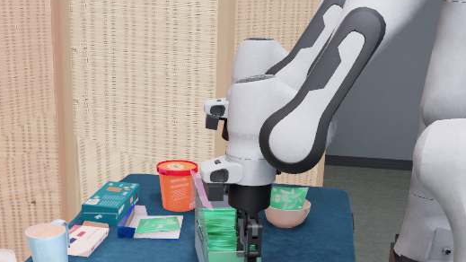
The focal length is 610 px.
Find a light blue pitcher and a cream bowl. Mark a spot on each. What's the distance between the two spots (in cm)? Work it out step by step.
Light blue pitcher: at (57, 240), depth: about 118.7 cm
Cream bowl: at (289, 218), depth: about 148.1 cm
Difference in the image plane: about 49.8 cm
Depth difference = 148.1 - 118.7 = 29.4 cm
Distance = sqrt(difference in the image plane^2 + depth difference^2) = sqrt(49.8^2 + 29.4^2) = 57.8 cm
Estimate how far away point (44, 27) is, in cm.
200.2
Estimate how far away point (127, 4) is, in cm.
196.7
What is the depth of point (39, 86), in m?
2.04
